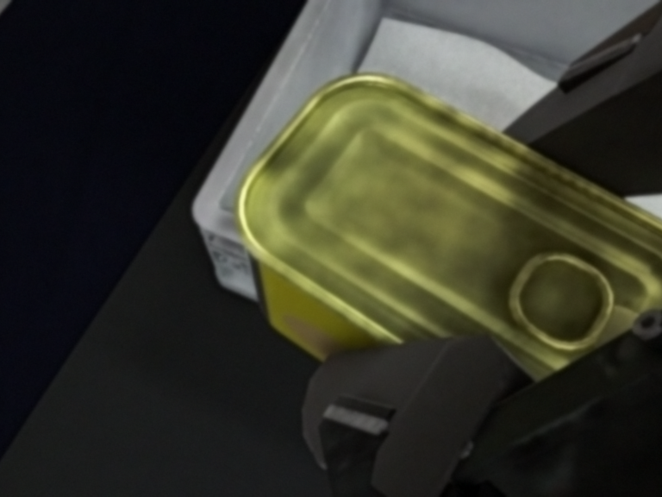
point (132, 437) z distance from camera (millimetres) ... 453
range to point (621, 361) (millimetres) ... 75
farther item, point (490, 449) vs point (67, 311) ... point (67, 311)
point (59, 209) depth value (millimetres) ... 525
point (580, 459) vs point (432, 0) closest ... point (580, 459)
point (621, 361) ↔ point (432, 0) distance (millimetres) ... 536
point-to-point distance point (59, 209)–point (67, 311) (millimetres) ... 86
d(point (132, 437), point (580, 459)) (millimetres) ... 420
